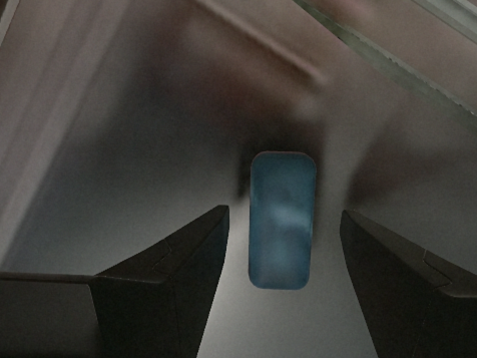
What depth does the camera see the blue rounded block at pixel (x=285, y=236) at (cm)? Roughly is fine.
Depth: 10 centimeters.
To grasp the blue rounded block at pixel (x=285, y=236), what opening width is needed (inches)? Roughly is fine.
Roughly 1 inch.
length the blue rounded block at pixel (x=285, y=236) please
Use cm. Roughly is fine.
Probably 5 centimeters.
